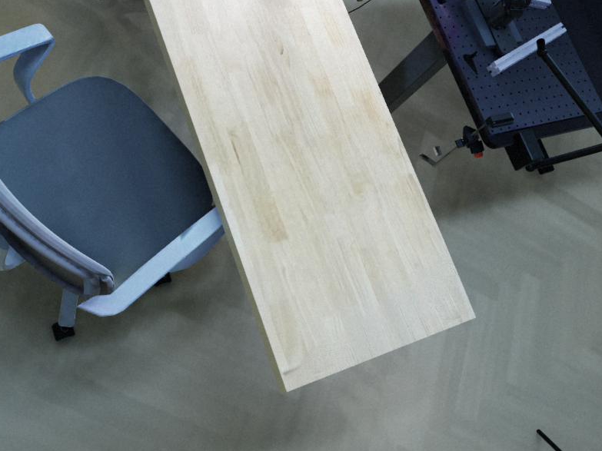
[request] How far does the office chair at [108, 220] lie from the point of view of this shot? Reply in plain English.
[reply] The office chair at [108, 220] has a depth from the camera of 1.53 m.
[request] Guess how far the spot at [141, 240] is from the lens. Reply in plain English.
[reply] The depth of the spot at [141, 240] is 1.55 m.
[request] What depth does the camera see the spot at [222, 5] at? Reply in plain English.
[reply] The spot at [222, 5] sits 1.57 m from the camera.
